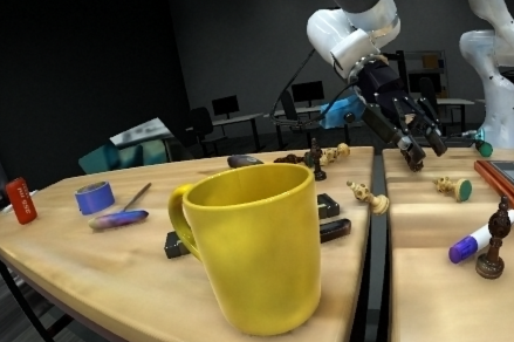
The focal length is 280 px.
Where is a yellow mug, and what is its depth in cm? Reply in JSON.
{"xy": [239, 247], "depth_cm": 14.7}
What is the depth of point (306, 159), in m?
0.521
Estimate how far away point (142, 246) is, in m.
0.349
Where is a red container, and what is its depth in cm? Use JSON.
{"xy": [20, 206], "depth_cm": 57.4}
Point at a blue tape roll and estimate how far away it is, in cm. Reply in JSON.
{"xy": [91, 203], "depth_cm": 53.0}
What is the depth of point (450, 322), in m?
0.146
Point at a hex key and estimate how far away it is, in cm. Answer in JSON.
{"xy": [127, 219], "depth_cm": 42.3}
